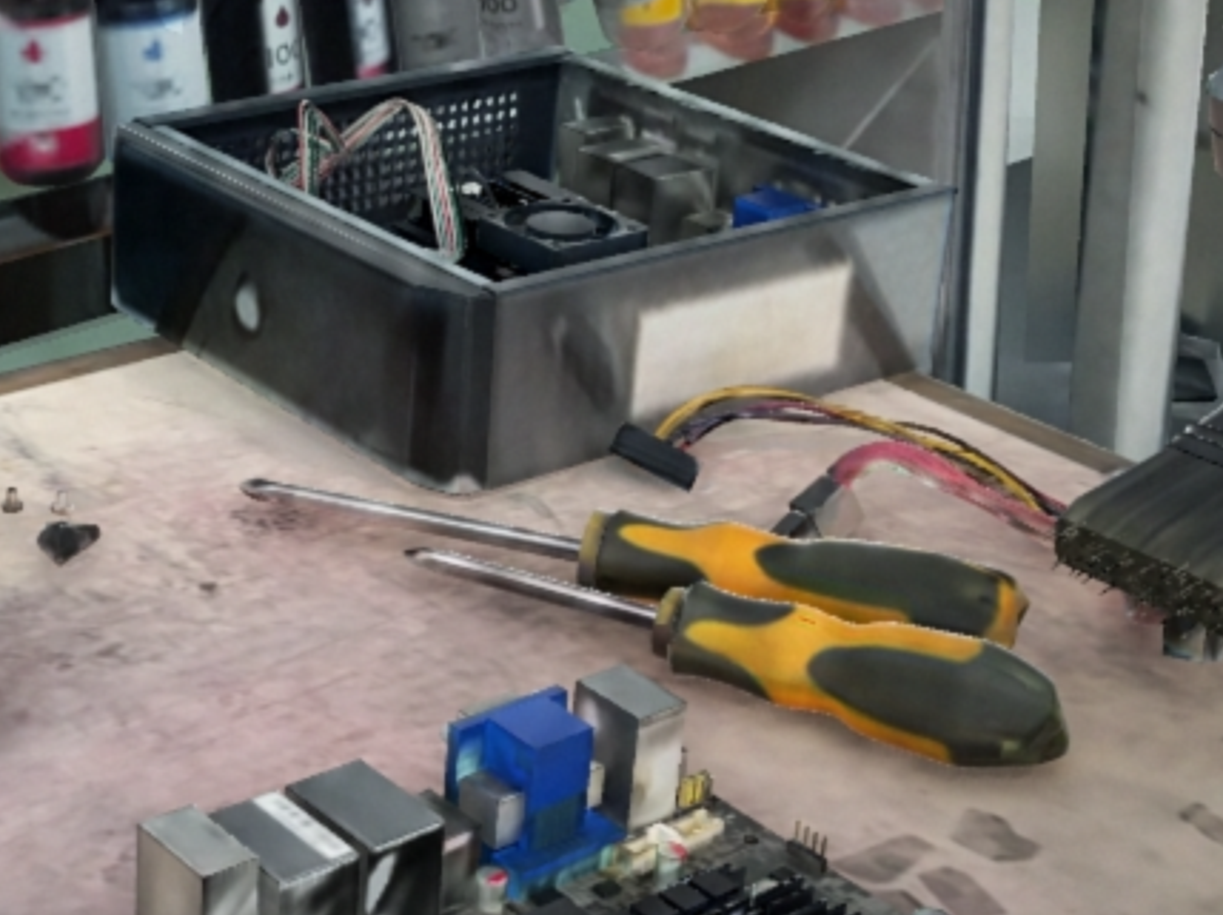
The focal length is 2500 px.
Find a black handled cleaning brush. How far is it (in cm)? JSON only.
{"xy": [1190, 540], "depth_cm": 54.5}
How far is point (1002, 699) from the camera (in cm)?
57.2
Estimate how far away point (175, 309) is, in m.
0.802
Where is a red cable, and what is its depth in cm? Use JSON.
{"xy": [833, 514], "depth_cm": 68.1}
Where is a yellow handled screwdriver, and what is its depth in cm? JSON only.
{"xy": [754, 651], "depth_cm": 60.3}
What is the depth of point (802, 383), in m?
0.778
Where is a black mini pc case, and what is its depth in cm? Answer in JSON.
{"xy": [813, 297], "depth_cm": 76.7}
